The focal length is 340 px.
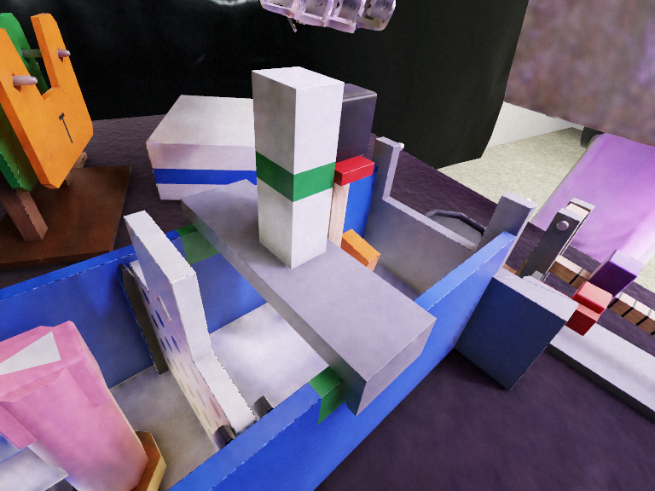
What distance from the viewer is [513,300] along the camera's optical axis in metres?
0.226

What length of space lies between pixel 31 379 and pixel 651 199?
2.122ft

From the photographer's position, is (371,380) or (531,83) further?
(531,83)

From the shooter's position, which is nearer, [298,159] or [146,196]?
[298,159]

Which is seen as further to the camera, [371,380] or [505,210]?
[505,210]

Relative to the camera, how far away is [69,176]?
41.6 cm

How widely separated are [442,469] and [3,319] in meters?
0.248

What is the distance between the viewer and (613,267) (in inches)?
9.71

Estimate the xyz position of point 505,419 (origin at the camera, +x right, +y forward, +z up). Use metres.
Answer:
(0.127, 0.240, -0.125)

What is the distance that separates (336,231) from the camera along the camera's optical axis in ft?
0.585

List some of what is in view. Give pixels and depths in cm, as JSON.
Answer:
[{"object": "baffle", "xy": [193, 361], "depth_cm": 12.8}, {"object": "grey slab", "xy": [370, 326], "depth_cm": 13.3}, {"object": "orange plate", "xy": [58, 147], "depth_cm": 31.4}]

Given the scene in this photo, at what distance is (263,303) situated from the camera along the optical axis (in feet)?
0.886

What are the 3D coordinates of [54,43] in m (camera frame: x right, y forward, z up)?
(-0.268, 0.330, 0.199)

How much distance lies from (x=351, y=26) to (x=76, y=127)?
1.043 ft

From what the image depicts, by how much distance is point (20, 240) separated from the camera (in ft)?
1.072

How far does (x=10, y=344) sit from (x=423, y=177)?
1.700ft

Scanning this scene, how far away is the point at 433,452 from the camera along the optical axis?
21.9 cm

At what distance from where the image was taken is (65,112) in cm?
33.6
